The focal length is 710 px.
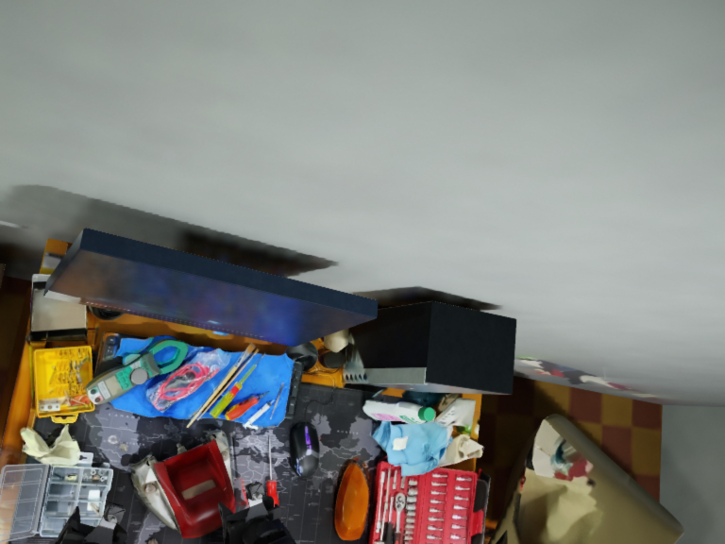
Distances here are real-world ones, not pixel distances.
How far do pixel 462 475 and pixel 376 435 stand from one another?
248 millimetres

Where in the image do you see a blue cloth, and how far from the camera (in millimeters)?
(269, 365), 1577 millimeters

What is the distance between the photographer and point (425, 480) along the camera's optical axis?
1.766 metres

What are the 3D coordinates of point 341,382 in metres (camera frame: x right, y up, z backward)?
(-0.051, -0.263, -1.711)

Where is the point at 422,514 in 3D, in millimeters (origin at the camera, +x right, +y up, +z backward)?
(147, -592, -1747)

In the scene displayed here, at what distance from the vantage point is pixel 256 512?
129.4cm

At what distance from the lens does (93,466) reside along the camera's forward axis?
1404 mm

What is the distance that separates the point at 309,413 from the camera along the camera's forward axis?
65.22 inches

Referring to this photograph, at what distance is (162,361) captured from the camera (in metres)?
1.454

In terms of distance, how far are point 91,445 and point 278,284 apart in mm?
546

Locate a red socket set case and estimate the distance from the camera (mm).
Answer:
[447,510], 1754 mm

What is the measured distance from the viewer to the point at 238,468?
5.097ft

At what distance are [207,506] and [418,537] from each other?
579 mm

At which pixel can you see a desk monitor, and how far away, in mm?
(251, 304), 1263 mm

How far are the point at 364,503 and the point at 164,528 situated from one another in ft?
1.485

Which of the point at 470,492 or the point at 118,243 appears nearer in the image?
the point at 118,243

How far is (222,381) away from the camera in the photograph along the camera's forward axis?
1.518 meters

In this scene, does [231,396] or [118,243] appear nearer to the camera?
[118,243]

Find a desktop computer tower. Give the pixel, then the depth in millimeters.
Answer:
(431, 331), 1449 millimeters

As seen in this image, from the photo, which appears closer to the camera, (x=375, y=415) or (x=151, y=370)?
(x=151, y=370)

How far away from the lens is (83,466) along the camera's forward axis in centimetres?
139.2
